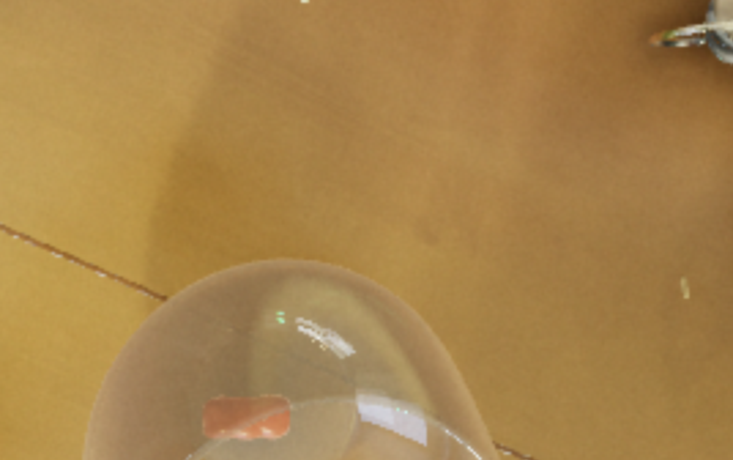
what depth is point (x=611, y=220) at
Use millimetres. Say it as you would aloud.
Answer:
two hundred fifty-eight millimetres
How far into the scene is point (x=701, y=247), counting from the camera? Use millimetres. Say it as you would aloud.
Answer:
two hundred sixty-six millimetres
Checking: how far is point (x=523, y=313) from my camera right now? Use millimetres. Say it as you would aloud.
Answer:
two hundred fifty-five millimetres
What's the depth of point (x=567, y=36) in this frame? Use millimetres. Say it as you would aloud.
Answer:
two hundred forty-nine millimetres
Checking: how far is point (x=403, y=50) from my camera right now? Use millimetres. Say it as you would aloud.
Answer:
two hundred thirty-nine millimetres
